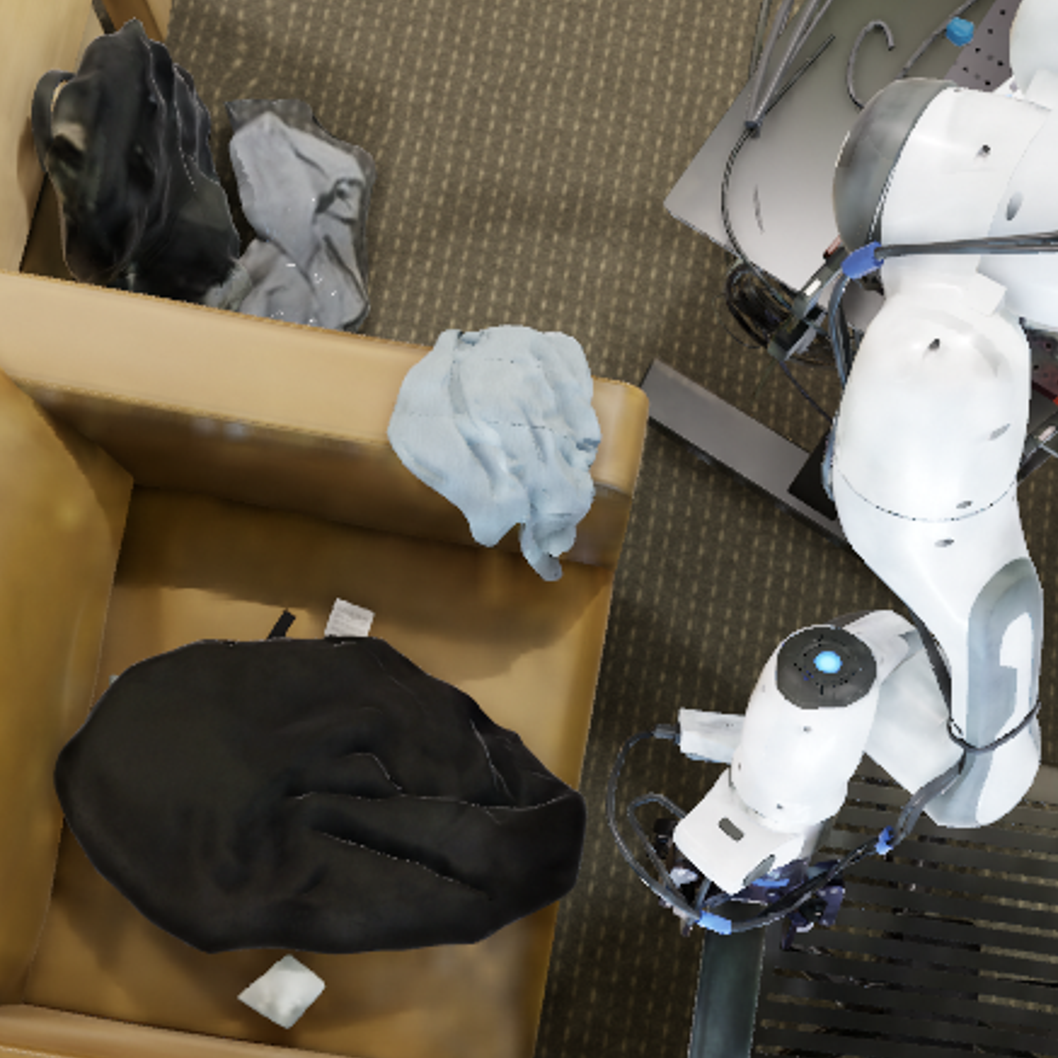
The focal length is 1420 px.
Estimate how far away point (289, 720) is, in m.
1.383
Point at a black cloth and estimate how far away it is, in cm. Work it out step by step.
Pixel: (378, 814)
Edge pixels: (138, 663), (470, 943)
Apparent size = sqrt((470 - 138)^2 + (943 - 663)^2) = 434 px
Real size ≈ 42.4 cm
Distance from the camera = focal length * real size / apparent size = 1420 * 42.4 / 434 = 138.7 cm
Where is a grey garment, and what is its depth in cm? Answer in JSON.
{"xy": [313, 257], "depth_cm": 201.0}
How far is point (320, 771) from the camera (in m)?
1.340
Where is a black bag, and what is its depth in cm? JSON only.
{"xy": [175, 204], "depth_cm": 190.6}
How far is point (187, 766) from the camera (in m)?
1.341
